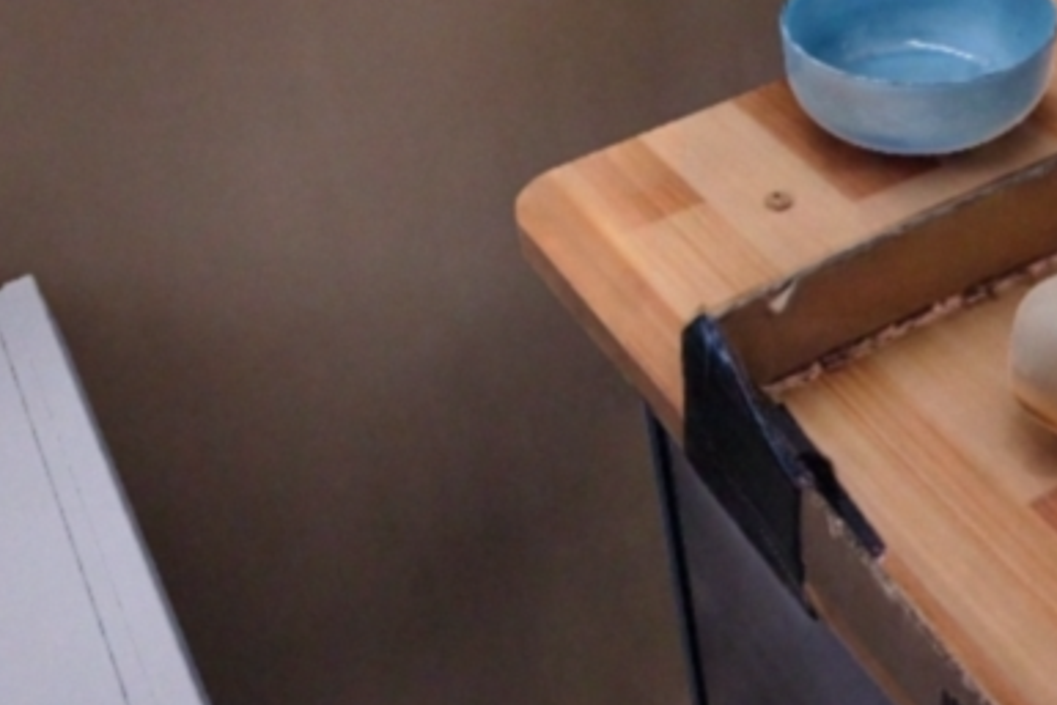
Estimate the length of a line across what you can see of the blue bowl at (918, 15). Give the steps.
Physical span ~ 6.8 cm
Edges: (785, 52), (1053, 52)
Apparent span = 1053 - 785 = 268 px
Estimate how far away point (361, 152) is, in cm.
45.6
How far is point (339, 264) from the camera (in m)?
0.475
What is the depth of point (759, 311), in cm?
31.2
